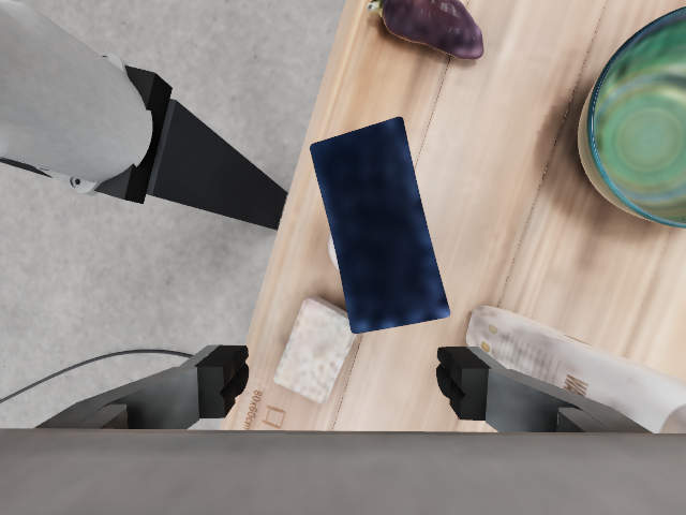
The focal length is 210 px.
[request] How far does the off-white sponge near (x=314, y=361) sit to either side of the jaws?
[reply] For the off-white sponge near (x=314, y=361): 3.5 cm to the left.
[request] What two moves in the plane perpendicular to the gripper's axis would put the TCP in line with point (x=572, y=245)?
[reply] Move 27.7 cm to the right and 4.6 cm up to align with point (x=572, y=245).
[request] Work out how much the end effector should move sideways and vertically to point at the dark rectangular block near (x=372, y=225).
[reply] Move 1.8 cm to the right and 5.9 cm up to align with the dark rectangular block near (x=372, y=225).
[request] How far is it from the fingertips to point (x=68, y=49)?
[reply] It measures 40.2 cm.
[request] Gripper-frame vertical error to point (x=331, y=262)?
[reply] In the tool frame, the vertical correction needed to align with point (x=331, y=262) is 2.3 cm up.
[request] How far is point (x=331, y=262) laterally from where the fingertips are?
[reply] About 1.6 cm to the left.
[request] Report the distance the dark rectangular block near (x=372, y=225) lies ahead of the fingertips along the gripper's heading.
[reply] 4.7 cm more.
